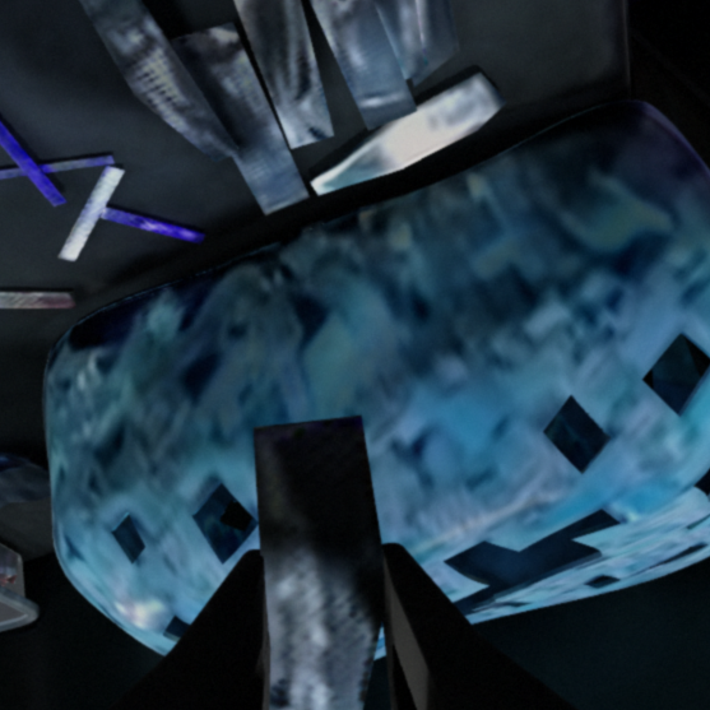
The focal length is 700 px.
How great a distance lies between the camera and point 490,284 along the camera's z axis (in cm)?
18.4

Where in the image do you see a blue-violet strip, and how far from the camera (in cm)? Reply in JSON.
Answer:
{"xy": [7, 138], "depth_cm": 17.6}

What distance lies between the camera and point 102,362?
227mm

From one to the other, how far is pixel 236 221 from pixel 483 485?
11.1 centimetres

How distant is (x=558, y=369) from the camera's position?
170mm

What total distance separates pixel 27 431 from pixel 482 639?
26.0 cm

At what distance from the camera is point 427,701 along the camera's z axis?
7.5 centimetres

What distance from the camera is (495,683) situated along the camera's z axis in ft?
0.229

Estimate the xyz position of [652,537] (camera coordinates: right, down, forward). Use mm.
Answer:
(81, 50, 198)

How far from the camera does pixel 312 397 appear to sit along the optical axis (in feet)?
0.615

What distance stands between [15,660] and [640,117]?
37.7 centimetres

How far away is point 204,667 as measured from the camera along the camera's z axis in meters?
0.074

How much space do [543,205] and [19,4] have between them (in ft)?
0.463

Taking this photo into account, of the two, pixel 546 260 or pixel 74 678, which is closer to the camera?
pixel 546 260

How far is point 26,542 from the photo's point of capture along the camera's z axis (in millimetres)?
372

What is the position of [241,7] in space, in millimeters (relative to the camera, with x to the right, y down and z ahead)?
(-27, -83, 161)

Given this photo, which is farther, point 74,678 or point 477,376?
point 74,678

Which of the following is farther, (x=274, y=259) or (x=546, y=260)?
(x=274, y=259)
